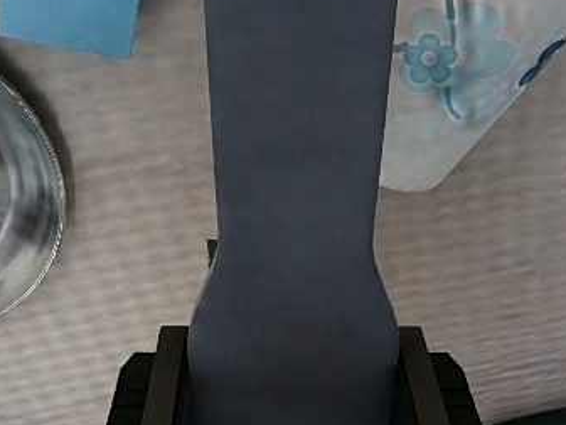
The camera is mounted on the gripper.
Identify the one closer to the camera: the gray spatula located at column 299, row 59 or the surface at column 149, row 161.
gray spatula located at column 299, row 59
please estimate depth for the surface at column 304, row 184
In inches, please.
4
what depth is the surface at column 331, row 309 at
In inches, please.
5
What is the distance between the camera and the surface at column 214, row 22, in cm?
10
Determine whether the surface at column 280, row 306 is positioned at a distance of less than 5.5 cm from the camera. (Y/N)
N
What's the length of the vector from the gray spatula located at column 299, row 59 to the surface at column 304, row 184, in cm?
2
